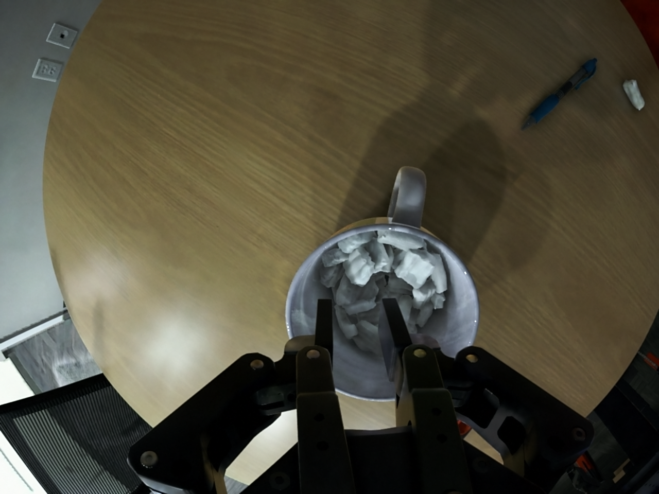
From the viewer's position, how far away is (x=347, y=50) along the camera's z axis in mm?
224

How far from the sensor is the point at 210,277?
28.7 cm

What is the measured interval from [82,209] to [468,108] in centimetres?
47.0

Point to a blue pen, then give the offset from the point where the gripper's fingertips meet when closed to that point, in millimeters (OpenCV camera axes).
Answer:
[540,113], offset (169, -149, 50)

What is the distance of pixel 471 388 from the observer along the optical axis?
92 millimetres

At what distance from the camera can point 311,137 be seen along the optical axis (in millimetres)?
244

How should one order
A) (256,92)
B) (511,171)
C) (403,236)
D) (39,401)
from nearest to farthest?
(403,236) → (511,171) → (256,92) → (39,401)

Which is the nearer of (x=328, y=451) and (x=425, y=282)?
(x=328, y=451)

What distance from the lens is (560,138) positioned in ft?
0.668

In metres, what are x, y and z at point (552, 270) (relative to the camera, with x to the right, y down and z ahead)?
(0.211, 0.022, 0.227)

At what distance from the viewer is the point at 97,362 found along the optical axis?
0.363m

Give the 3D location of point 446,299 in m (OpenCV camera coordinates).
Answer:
(0.093, 0.042, 0.223)

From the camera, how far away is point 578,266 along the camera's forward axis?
221 mm

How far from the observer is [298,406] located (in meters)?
0.072

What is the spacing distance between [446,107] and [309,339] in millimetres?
215

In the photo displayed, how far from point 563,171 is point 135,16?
1.715 ft

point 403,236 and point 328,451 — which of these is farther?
point 403,236

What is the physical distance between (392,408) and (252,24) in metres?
0.419
